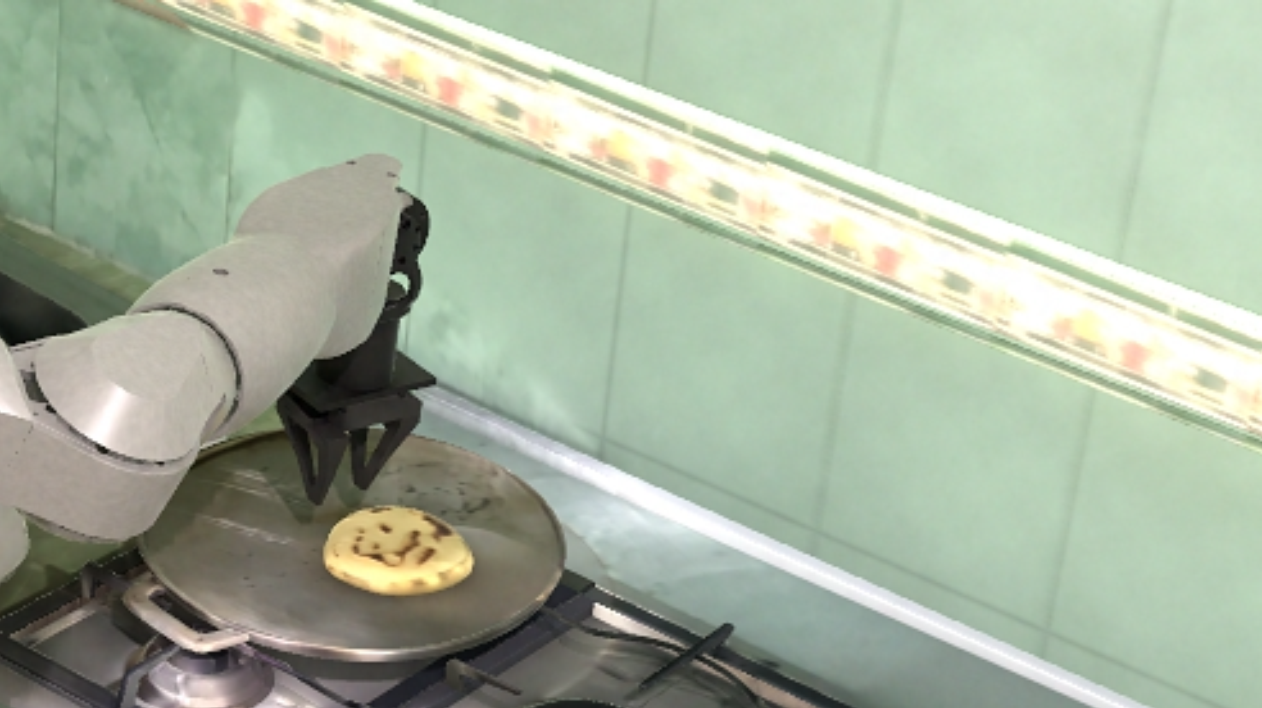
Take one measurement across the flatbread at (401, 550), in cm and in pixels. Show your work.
Actual size: about 10.6 cm
Edge pixels: (323, 550), (468, 550)
Size in pixels = 468 - 323 = 145 px
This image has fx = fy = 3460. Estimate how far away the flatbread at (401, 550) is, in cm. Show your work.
Depth = focal length * actual size / size in pixels = 3460 * 10.6 / 145 = 252.9 cm
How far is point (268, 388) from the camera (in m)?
2.157
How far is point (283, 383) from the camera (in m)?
2.181
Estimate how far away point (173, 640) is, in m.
2.424
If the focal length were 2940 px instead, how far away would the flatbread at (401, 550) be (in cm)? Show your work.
Depth = focal length * actual size / size in pixels = 2940 * 10.6 / 145 = 214.9 cm
